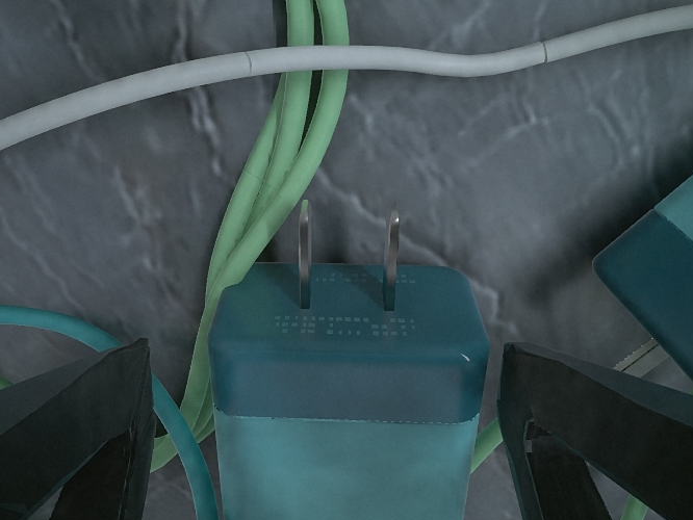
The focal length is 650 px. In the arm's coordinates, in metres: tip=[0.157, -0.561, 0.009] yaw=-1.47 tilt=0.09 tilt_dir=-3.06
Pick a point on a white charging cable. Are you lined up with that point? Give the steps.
White charging cable: pixel (456, 65)
Spot straight below the gripper: (324, 317)
Error right in the picture ≈ 0.018 m
Error up in the picture ≈ 0.044 m
Picture right, in the arm's axes = (cos(yaw), sin(yaw)) = (cos(-1.47), sin(-1.47)) = (0.101, -0.995)
Picture up, in the arm's axes = (-sin(yaw), cos(yaw)) = (0.995, 0.101)
Move = error right × picture right + error up × picture up = 0.018 × (0.101, -0.995) + 0.044 × (0.995, 0.101) = (0.046, -0.013) m
Goal = tip + move = (0.157, -0.561) + (0.046, -0.013) = (0.203, -0.574) m
Length of the move = √(0.046² + (-0.013)²) = 0.048 m
Lined up (within 0.02 m)? 0.048 ≥ 0.02, so no
